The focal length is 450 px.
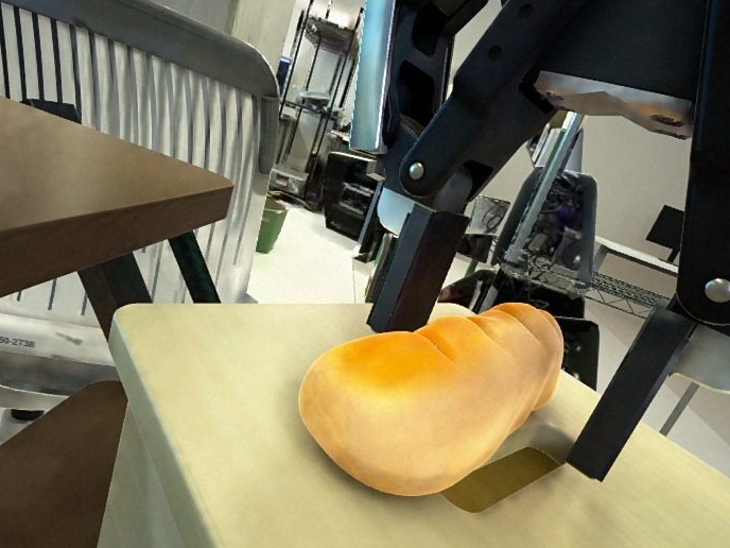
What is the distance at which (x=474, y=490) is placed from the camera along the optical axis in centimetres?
17.4

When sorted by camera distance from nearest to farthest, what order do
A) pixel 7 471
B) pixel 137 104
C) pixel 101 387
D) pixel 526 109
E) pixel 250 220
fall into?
pixel 526 109, pixel 7 471, pixel 101 387, pixel 137 104, pixel 250 220

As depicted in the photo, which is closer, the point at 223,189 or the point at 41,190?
the point at 41,190

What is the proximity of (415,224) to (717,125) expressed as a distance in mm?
61

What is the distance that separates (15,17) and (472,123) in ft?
1.582

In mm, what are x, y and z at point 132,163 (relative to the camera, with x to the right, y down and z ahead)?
(-91, -43, 173)

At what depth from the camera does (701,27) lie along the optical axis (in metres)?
0.077

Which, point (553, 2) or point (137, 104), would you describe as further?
point (137, 104)

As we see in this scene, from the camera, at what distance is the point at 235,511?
0.068 metres

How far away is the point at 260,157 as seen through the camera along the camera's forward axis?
498 mm

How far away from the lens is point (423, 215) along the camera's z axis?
0.111 metres

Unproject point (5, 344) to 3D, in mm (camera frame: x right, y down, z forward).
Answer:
(-398, 78, 490)

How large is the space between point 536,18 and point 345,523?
0.324 feet

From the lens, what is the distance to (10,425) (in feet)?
2.404

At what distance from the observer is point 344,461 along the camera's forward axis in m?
0.077

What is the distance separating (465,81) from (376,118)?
0.026 meters

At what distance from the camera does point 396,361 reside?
0.260 feet
